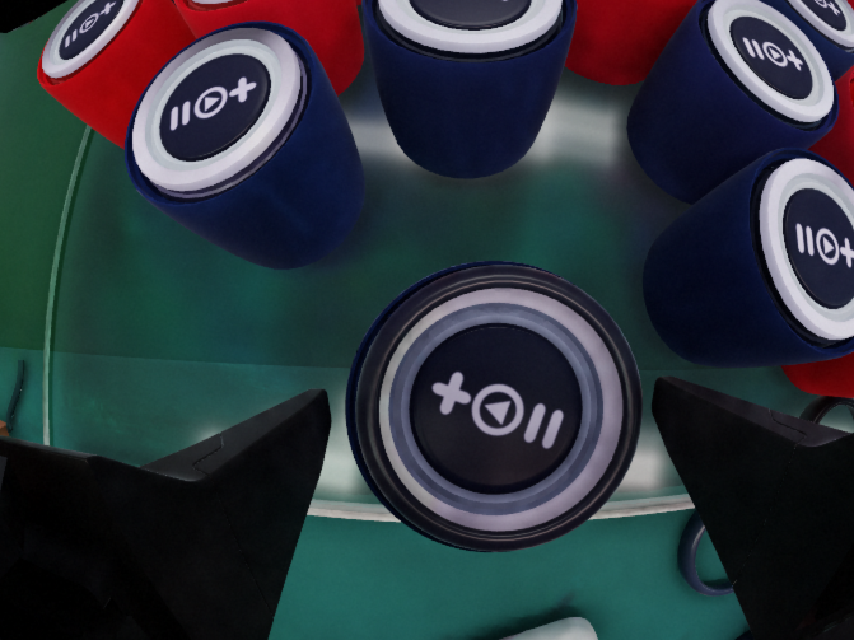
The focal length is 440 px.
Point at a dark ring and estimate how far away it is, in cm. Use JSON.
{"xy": [551, 284], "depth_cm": 11.5}
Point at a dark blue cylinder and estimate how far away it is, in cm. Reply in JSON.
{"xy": [495, 449], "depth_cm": 11.6}
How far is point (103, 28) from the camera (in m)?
0.135
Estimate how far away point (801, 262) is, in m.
0.123
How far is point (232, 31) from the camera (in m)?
0.129
